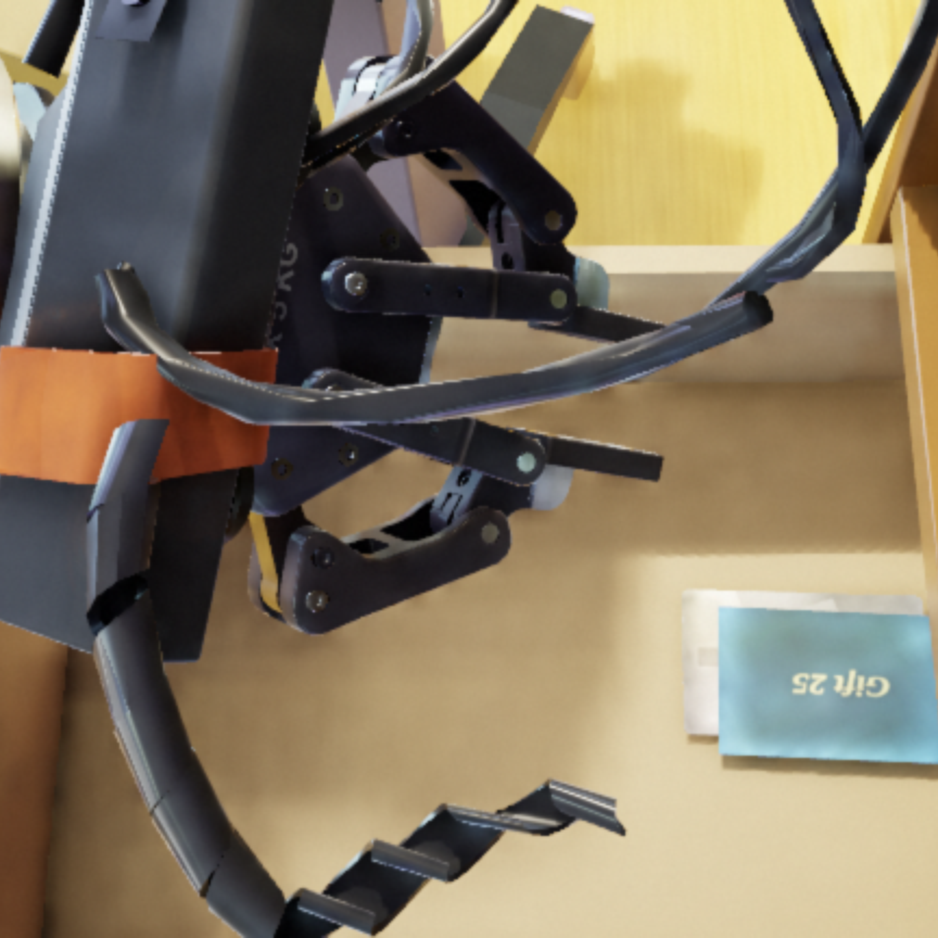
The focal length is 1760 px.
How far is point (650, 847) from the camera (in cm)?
59.8
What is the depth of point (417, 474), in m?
0.646
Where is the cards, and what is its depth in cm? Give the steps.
Location: (847, 698)
Endpoints: (827, 757), (833, 612)
Size in pixels = sqrt((833 - 827)^2 + (757 - 612)^2) = 145 px
True size: about 5.2 cm
Depth = focal length * true size / size in pixels = 1760 * 5.2 / 145 = 63.1 cm
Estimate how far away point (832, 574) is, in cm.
63.6
